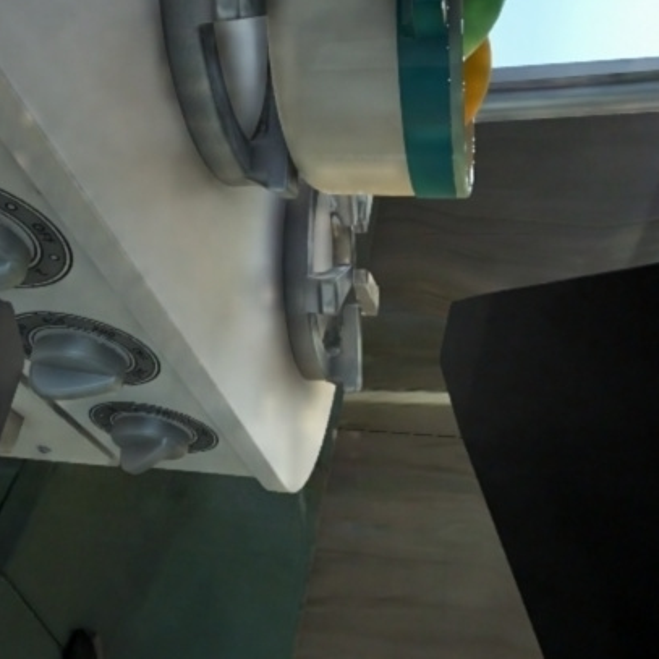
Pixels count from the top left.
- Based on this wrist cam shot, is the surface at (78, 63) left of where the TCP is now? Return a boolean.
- True
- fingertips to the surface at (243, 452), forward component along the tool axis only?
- 137 millimeters.
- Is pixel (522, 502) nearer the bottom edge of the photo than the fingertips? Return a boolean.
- True.
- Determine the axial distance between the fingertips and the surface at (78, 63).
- 95 millimeters.
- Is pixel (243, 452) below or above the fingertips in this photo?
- Below.
